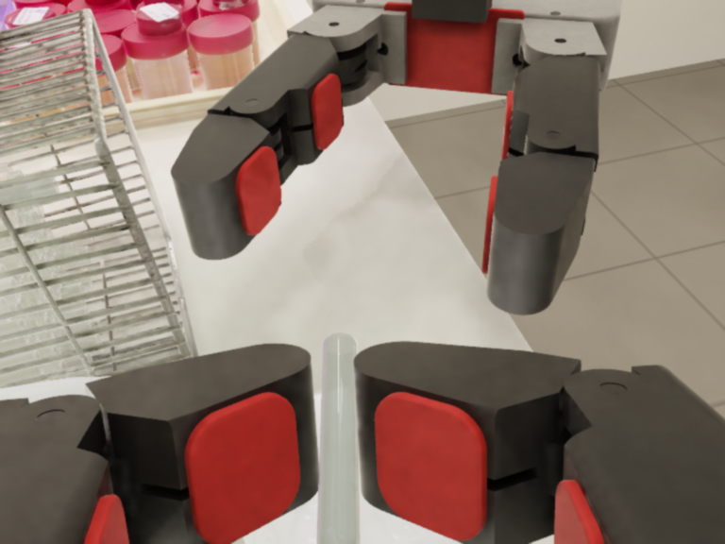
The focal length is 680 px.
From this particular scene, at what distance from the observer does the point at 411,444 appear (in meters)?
0.162

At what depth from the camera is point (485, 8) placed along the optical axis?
1.171ft

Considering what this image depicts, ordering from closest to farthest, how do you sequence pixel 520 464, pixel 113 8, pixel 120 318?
pixel 520 464
pixel 120 318
pixel 113 8

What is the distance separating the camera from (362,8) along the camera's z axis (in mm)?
390

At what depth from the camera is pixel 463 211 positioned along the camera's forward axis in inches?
77.93

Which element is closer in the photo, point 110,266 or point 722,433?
point 722,433

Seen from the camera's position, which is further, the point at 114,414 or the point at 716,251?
the point at 716,251

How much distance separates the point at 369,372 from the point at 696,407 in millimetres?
74

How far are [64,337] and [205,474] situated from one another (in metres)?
0.159

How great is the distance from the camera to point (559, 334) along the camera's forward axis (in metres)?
1.595

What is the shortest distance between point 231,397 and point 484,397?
0.194ft

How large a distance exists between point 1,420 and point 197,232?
0.446 feet

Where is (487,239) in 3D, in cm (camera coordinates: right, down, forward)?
(4.6, -1.2, 25.0)

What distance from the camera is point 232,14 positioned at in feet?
1.931

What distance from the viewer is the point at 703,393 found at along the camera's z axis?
144.8cm

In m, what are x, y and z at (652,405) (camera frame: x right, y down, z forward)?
(0.061, 0.028, 0.143)

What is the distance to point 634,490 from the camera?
0.115 m
